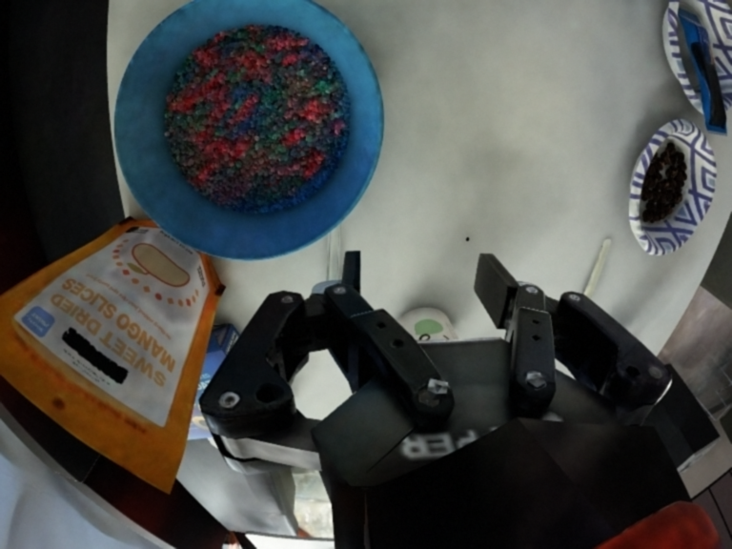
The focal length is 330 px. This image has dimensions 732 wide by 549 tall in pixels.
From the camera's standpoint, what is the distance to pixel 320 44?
17.4cm

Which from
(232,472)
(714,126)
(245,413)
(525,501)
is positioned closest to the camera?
(525,501)

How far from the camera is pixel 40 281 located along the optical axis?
0.472ft

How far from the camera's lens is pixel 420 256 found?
0.298 meters

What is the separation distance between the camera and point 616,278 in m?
0.322

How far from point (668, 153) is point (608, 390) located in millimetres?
324

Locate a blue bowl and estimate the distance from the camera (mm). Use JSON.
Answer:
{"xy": [193, 216], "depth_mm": 218}

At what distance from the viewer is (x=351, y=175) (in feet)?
0.681

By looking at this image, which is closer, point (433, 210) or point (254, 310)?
point (433, 210)

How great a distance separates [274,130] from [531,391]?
0.211m

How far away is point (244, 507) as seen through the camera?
4.226ft

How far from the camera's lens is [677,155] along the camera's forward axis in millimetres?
231

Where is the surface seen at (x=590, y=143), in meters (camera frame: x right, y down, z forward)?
(0.203, -0.119, 0.240)

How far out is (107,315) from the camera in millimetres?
165

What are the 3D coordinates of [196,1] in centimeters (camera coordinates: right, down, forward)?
(-9.5, -15.4, 12.7)

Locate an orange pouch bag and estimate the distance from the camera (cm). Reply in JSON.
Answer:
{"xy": [135, 336], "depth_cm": 17.5}

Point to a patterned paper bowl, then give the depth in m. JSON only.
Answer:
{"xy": [701, 158], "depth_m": 0.214}

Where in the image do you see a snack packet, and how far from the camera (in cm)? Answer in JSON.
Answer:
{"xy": [710, 116], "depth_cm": 16.9}

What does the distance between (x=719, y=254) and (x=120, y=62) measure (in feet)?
3.224

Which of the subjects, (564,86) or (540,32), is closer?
(540,32)

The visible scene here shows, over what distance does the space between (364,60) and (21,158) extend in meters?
0.792
